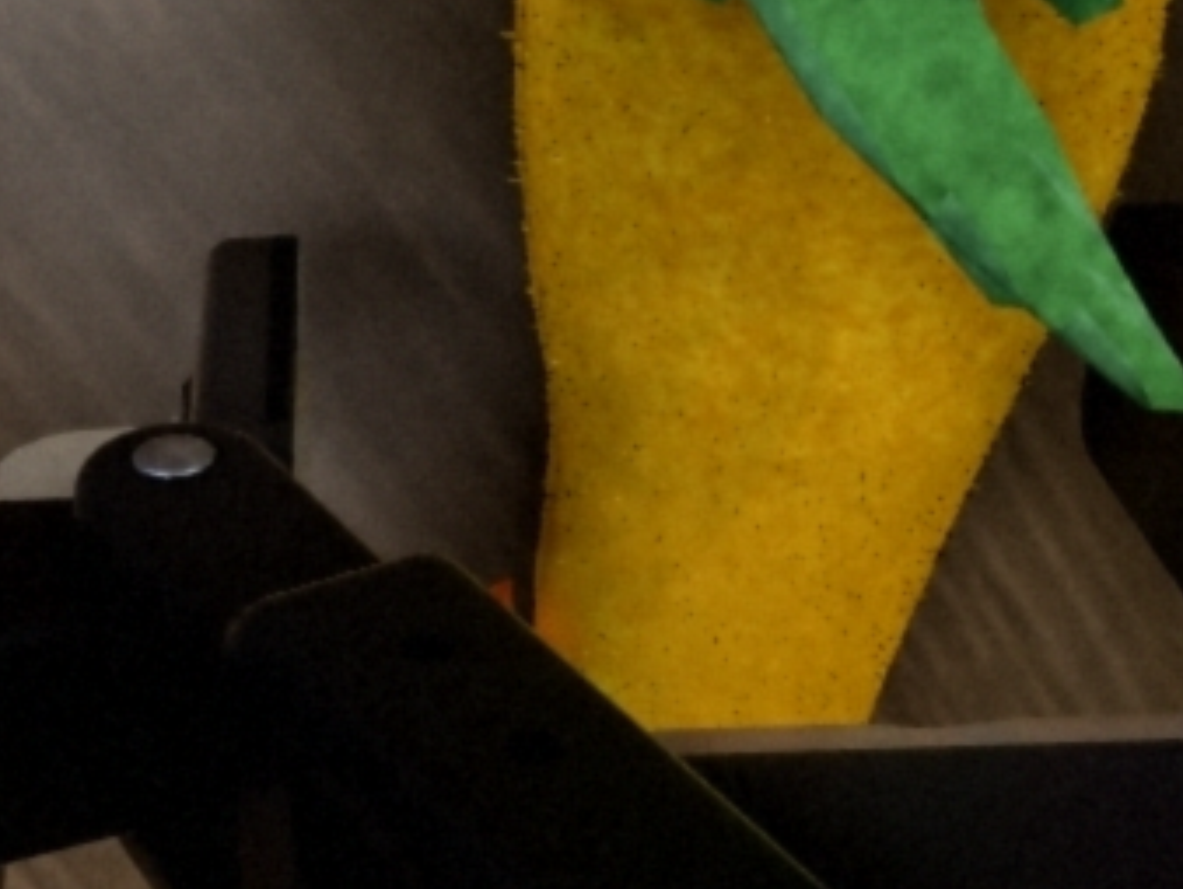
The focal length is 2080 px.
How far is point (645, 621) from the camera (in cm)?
16.5
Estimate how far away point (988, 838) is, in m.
0.09
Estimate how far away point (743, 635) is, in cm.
16.3
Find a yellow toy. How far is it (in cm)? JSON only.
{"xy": [841, 29], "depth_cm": 10.2}
